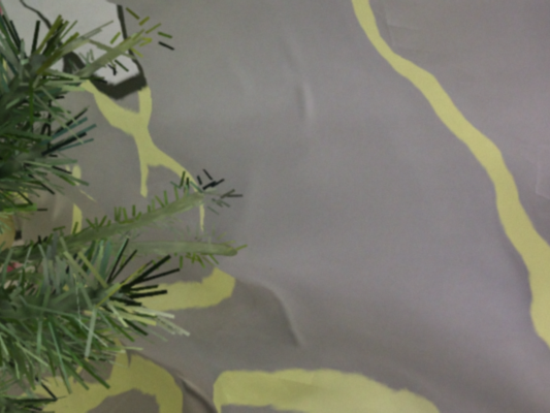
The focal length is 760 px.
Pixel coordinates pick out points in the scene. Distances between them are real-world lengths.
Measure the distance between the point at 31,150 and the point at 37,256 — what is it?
0.05 m

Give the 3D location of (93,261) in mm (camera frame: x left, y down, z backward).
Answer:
(50, 15, -207)

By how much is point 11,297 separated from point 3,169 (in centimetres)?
4.6

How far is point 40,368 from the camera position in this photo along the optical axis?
0.26 m

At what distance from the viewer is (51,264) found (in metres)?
0.19

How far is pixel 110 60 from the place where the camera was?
0.25 metres

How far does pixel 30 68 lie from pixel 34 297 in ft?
0.21

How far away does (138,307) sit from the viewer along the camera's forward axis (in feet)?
0.64

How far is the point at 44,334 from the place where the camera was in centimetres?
25.5

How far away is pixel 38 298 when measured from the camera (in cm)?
21.0

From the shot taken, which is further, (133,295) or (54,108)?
(54,108)

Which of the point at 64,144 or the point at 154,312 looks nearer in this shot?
the point at 154,312

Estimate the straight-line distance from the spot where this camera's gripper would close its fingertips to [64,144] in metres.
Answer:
0.06

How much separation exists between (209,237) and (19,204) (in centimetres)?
13.4

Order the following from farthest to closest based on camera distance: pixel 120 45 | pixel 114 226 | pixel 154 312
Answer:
pixel 114 226, pixel 120 45, pixel 154 312

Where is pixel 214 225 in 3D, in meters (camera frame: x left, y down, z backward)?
(0.023, 0.007, -0.289)

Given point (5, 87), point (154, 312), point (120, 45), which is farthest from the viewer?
point (120, 45)

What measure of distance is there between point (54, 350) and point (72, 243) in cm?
3.8

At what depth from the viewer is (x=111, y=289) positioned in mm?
199

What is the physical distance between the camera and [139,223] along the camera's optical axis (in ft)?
0.90

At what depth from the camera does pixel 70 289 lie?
19.8cm

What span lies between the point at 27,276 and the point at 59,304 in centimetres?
24.3

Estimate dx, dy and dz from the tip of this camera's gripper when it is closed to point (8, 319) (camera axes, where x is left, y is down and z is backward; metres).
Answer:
(-0.002, 0.010, -0.027)

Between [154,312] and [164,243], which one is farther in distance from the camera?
[164,243]

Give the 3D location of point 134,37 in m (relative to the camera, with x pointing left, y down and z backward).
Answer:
(0.047, -0.056, -0.251)
